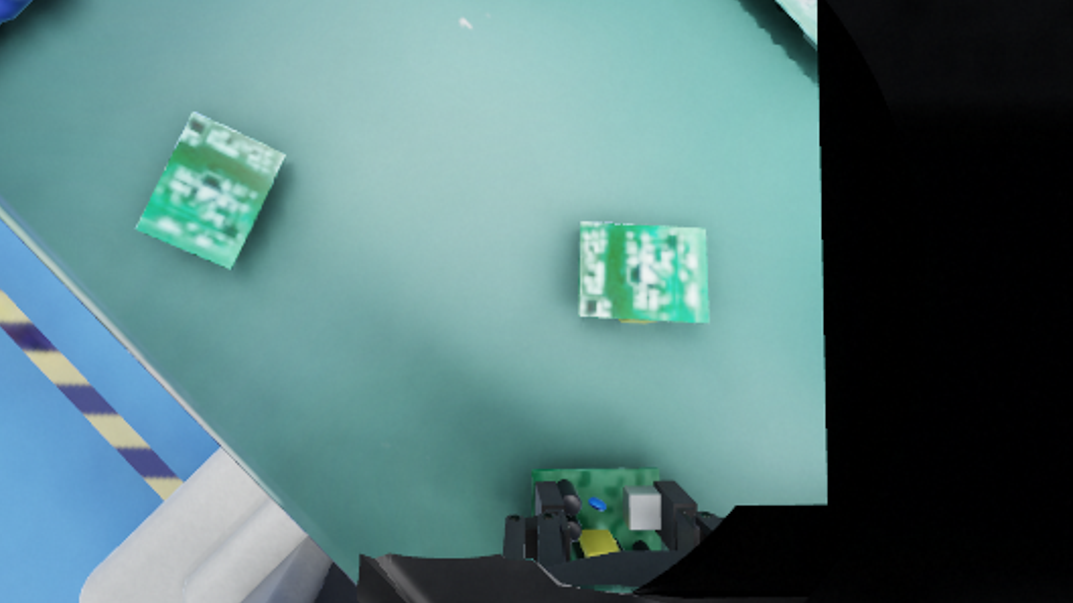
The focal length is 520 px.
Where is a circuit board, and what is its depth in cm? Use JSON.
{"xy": [220, 169], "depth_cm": 19.2}
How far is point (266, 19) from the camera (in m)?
0.212
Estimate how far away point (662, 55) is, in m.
0.213
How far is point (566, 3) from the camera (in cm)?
21.3
